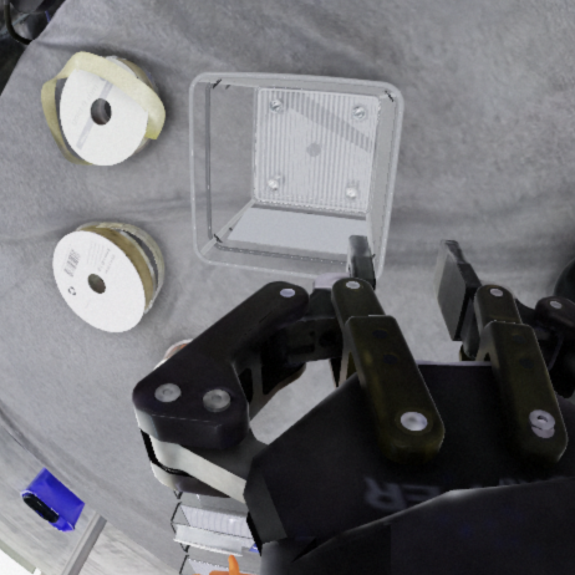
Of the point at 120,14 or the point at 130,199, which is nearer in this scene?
the point at 120,14

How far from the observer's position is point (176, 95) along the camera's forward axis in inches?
11.77

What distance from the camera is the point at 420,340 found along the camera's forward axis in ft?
1.150

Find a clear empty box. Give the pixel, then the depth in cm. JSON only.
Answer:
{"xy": [276, 179], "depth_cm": 28.4}

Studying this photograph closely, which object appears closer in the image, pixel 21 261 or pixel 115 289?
pixel 115 289

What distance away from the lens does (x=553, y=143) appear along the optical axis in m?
0.252

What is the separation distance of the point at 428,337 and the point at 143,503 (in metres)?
0.493

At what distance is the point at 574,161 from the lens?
0.833 feet

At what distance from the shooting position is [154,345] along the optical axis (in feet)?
1.373

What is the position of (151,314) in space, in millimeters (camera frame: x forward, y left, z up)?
(401, 125, -25)

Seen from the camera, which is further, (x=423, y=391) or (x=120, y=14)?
(x=120, y=14)

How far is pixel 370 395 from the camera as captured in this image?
0.083m

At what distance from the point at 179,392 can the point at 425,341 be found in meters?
0.296

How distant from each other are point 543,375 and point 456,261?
0.220 ft

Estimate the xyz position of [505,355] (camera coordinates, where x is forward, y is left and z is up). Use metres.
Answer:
(0.090, -0.048, -0.015)

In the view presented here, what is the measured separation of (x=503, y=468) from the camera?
7.1 centimetres

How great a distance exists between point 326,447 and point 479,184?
25.5 cm

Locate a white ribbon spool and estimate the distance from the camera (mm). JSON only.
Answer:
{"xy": [105, 141], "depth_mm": 305}

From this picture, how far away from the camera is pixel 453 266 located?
14.7cm
